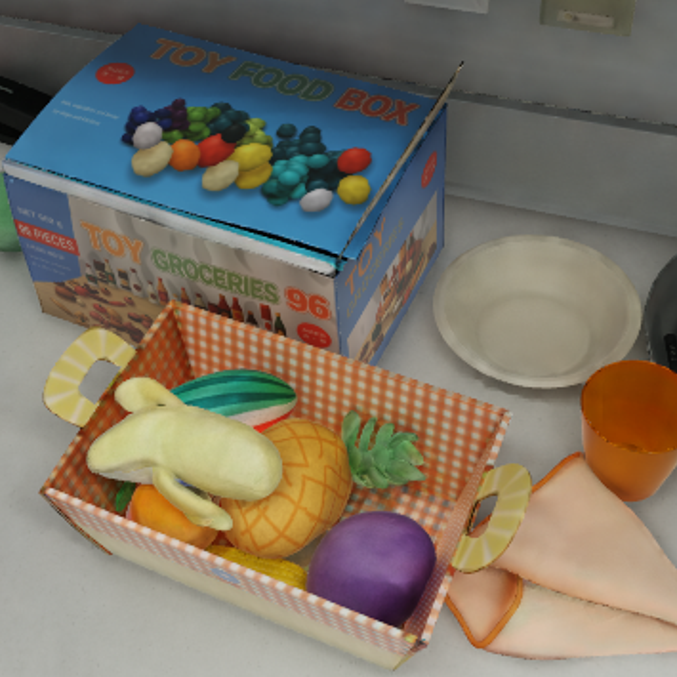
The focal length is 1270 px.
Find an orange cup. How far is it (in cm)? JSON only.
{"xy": [622, 424], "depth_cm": 92.7}
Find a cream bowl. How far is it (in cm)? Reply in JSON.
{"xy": [578, 309], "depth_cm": 102.7}
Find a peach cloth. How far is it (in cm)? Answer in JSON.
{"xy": [592, 552], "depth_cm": 85.4}
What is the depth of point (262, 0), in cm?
108.8
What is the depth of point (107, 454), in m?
0.800
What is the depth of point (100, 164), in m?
0.933
